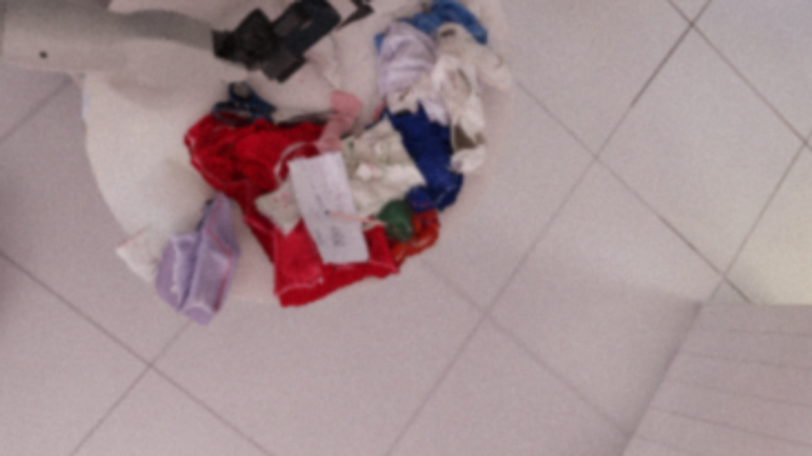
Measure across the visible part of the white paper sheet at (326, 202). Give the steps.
Actual span ≈ 21.7 cm
Opposite edges: (313, 156), (344, 264)
Span in pixels = √((344 − 313)² + (264 − 156)²) = 112 px
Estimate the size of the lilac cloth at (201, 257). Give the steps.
Actual span ≈ 22.1 cm
Opposite edges: (179, 313), (226, 196)
Span in pixels = √((226 − 179)² + (313 − 196)²) = 126 px
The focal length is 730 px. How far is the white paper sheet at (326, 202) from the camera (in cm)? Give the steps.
Depth = focal length × actual span ÷ span in pixels = 730 × 21.7 ÷ 112 = 141.4 cm
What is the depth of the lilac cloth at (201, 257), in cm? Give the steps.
Depth = focal length × actual span ÷ span in pixels = 730 × 22.1 ÷ 126 = 128.0 cm
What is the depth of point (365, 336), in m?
2.09
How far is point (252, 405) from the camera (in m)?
1.95
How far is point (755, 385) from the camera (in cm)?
206.8
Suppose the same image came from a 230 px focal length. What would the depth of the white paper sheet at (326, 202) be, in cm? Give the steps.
Depth = focal length × actual span ÷ span in pixels = 230 × 21.7 ÷ 112 = 44.6 cm
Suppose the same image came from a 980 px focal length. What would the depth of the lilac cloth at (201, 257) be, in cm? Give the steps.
Depth = focal length × actual span ÷ span in pixels = 980 × 22.1 ÷ 126 = 171.9 cm
